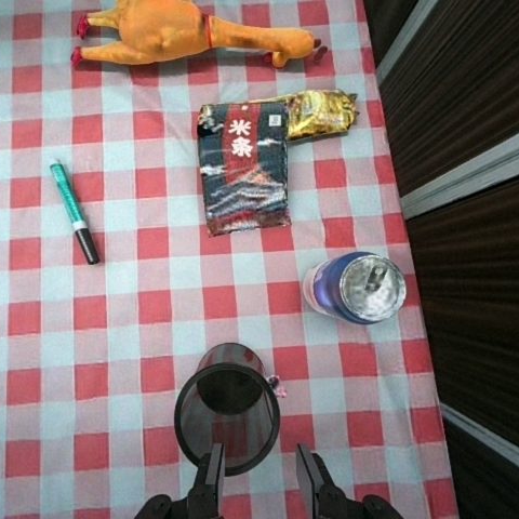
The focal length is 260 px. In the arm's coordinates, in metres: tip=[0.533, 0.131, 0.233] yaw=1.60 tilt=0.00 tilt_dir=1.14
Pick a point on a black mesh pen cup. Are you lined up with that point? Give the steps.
Black mesh pen cup: pixel (241, 409)
Going straight down, the gripper lands at: (251, 378)
Error right in the image ≈ -0.013 m
Error up in the image ≈ -0.036 m
Image right, in the arm's axes = (cos(yaw), sin(yaw)) = (cos(1.60), sin(1.60)) = (-0.029, 1.000)
Image up, in the arm's axes = (-sin(yaw), cos(yaw)) = (-1.000, -0.029)
Move = error right × image right + error up × image up = -0.013 × (-0.029, 1.000) + (-0.036) × (-1.000, -0.029) = (0.036, -0.012) m
Target = tip + move = (0.533, 0.131) + (0.036, -0.012) = (0.569, 0.119) m
Length of the move = √(0.036² + (-0.012)²) = 0.038 m
Lined up (within 0.02 m)? 0.038 ≥ 0.02, so no
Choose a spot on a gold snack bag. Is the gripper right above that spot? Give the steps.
Gold snack bag: pixel (322, 107)
Going straight down, the gripper lands at: (251, 378)
Error right in the image ≈ 0.090 m
Error up in the image ≈ 0.335 m
Image right, in the arm's axes = (cos(yaw), sin(yaw)) = (cos(1.60), sin(1.60)) = (-0.029, 1.000)
Image up, in the arm's axes = (-sin(yaw), cos(yaw)) = (-1.000, -0.029)
Move = error right × image right + error up × image up = 0.090 × (-0.029, 1.000) + 0.335 × (-1.000, -0.029) = (-0.338, 0.080) m
Target = tip + move = (0.533, 0.131) + (-0.338, 0.080) = (0.195, 0.211) m
Length of the move = √((-0.338)² + 0.080²) = 0.347 m
Lined up (within 0.02 m)? 0.347 ≥ 0.02, so no
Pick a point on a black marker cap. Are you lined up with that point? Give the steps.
Black marker cap: pixel (82, 239)
Going straight down, the gripper lands at: (251, 378)
Error right in the image ≈ -0.206 m
Error up in the image ≈ 0.167 m
Image right, in the arm's axes = (cos(yaw), sin(yaw)) = (cos(1.60), sin(1.60)) = (-0.029, 1.000)
Image up, in the arm's axes = (-sin(yaw), cos(yaw)) = (-1.000, -0.029)
Move = error right × image right + error up × image up = -0.206 × (-0.029, 1.000) + 0.167 × (-1.000, -0.029) = (-0.161, -0.211) m
Target = tip + move = (0.533, 0.131) + (-0.161, -0.211) = (0.372, -0.080) m
Length of the move = √((-0.161)² + (-0.211)²) = 0.265 m
Lined up (within 0.02 m)? 0.265 ≥ 0.02, so no
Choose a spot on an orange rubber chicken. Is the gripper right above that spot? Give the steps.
Orange rubber chicken: pixel (145, 40)
Going straight down, the gripper lands at: (251, 378)
Error right in the image ≈ -0.129 m
Error up in the image ≈ 0.406 m
Image right, in the arm's axes = (cos(yaw), sin(yaw)) = (cos(1.60), sin(1.60)) = (-0.029, 1.000)
Image up, in the arm's axes = (-sin(yaw), cos(yaw)) = (-1.000, -0.029)
Move = error right × image right + error up × image up = -0.129 × (-0.029, 1.000) + 0.406 × (-1.000, -0.029) = (-0.402, -0.141) m
Target = tip + move = (0.533, 0.131) + (-0.402, -0.141) = (0.131, -0.010) m
Length of the move = √((-0.402)² + (-0.141)²) = 0.426 m
Lined up (within 0.02 m)? 0.426 ≥ 0.02, so no
